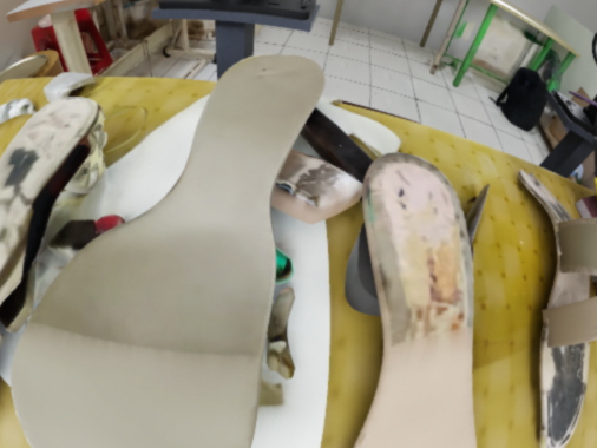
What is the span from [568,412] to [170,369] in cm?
23.2

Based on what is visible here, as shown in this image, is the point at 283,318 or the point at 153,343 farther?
the point at 283,318

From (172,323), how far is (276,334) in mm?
48

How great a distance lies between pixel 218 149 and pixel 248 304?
6.7 cm

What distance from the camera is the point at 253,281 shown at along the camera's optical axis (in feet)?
0.335

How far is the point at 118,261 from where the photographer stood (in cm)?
9.5

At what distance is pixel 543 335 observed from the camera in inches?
4.87

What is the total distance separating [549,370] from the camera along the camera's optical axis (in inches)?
4.47

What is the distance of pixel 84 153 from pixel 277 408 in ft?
0.489

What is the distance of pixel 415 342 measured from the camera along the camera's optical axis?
0.098 m

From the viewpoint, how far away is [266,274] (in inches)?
4.12

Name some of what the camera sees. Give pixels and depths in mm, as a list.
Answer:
- black bag (520, 109): 1531 mm
- beige shoe sole (33, 188): 97 mm

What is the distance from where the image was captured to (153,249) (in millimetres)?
100

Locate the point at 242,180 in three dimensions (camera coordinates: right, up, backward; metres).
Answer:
(-0.023, 0.018, -0.118)

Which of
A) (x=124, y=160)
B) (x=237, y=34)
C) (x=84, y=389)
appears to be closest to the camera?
(x=84, y=389)

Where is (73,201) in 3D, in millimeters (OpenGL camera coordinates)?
(-143, 12, -148)

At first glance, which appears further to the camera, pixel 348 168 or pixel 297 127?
pixel 348 168

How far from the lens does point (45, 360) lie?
2.82 inches
